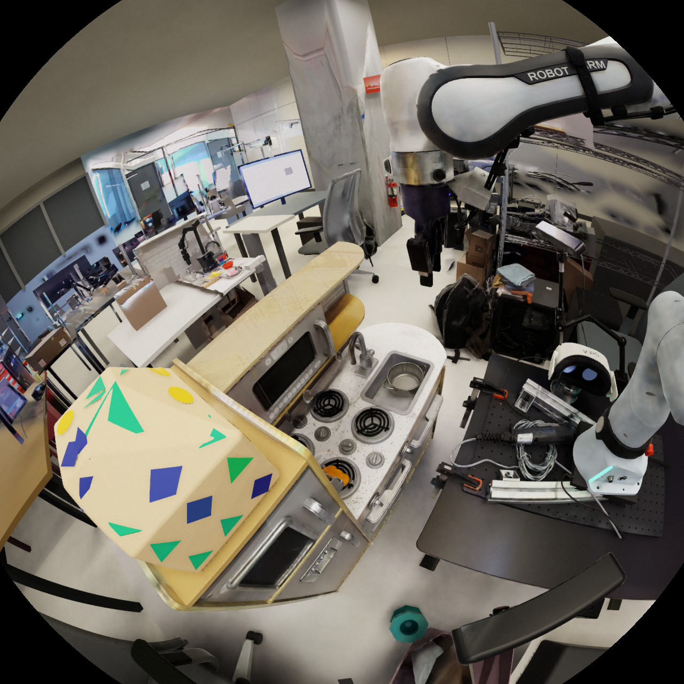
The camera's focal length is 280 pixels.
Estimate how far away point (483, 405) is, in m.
0.662
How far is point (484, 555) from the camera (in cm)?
39.5
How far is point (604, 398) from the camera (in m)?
0.557
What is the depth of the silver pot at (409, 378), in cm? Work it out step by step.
Real size: about 13.6 cm
Edge pixels: (395, 395), (412, 362)
Apparent size = sqrt((412 - 395)^2 + (395 - 362)^2) = 37 px
Depth = focal length * real size / apparent size = 280 * 13.6 / 37 = 102.9 cm
